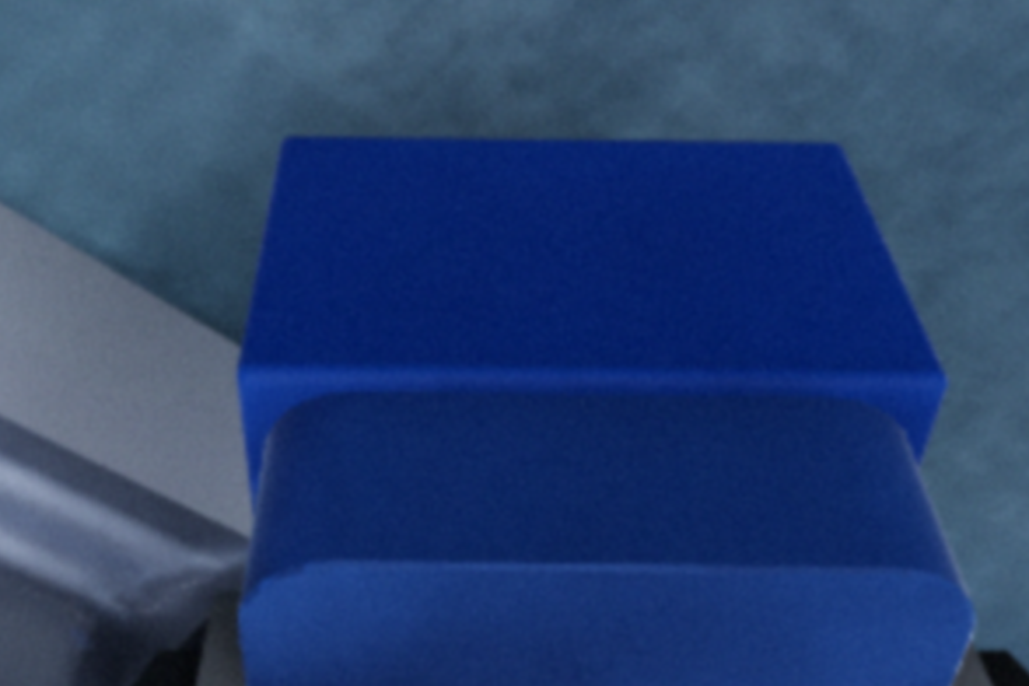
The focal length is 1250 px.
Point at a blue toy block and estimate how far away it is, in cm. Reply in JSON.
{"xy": [488, 579], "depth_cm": 9.7}
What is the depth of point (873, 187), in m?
0.236
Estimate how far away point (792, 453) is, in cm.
10.6
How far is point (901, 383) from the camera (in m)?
0.111
